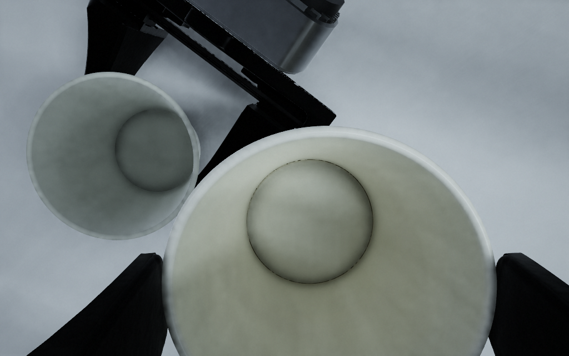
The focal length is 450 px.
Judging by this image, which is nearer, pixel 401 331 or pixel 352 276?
pixel 401 331

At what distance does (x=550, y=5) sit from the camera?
0.279 meters

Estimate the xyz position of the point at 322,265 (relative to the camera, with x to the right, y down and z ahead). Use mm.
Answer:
(15, 35, 179)

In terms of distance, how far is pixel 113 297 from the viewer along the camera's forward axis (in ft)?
0.278

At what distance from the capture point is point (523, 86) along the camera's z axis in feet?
0.928

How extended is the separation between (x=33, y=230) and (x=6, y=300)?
54 millimetres

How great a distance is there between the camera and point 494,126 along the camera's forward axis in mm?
286

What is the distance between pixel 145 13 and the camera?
228 millimetres

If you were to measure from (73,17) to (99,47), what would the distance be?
0.095 m

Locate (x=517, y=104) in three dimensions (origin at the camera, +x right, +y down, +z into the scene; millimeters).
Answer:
(147, -47, 284)

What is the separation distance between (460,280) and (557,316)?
3.2 centimetres

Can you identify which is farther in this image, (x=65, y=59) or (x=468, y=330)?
(x=65, y=59)

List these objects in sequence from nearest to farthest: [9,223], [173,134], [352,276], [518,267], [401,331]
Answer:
[518,267] < [401,331] < [352,276] < [173,134] < [9,223]

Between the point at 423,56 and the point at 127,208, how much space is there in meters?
0.201

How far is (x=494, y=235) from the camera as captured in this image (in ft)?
0.953

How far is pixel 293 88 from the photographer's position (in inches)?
8.80

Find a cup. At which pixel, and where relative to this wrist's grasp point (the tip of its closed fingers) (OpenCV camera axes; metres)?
(93, 160), offset (-0.119, -0.035, 0.144)

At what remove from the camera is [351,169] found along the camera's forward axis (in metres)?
0.168
